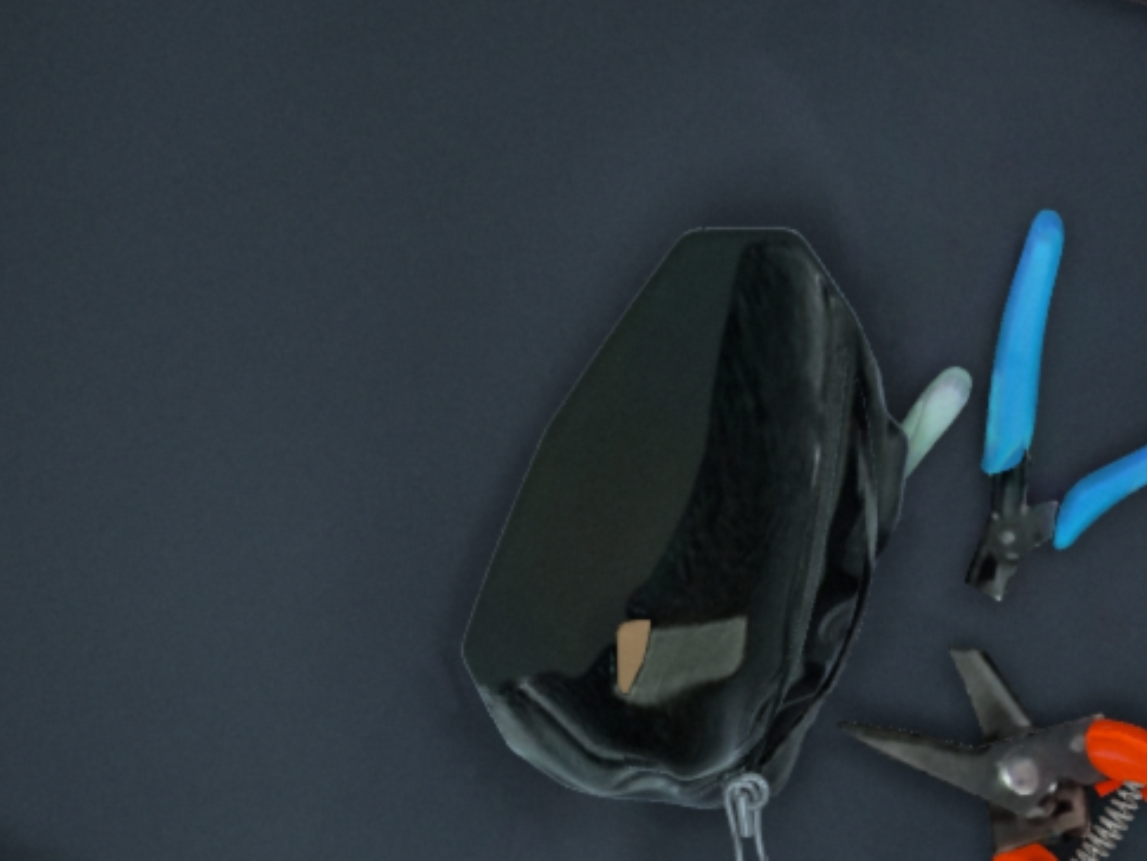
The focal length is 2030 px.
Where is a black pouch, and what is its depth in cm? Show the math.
Position in the image: (689, 601)
Endpoints: (594, 794), (813, 253)
Span in the image = sqrt((813 - 594)**2 + (794 - 253)**2) = 584 px
Real span ~ 17.4 cm
Depth = focal length * real span / span in the image = 2030 * 17.4 / 584 = 60.5 cm
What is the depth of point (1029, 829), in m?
0.612
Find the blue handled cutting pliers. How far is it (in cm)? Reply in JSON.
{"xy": [1013, 372], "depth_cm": 62.3}
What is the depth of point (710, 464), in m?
0.592
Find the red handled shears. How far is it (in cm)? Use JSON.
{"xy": [1051, 798], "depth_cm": 60.9}
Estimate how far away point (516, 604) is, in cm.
61.4
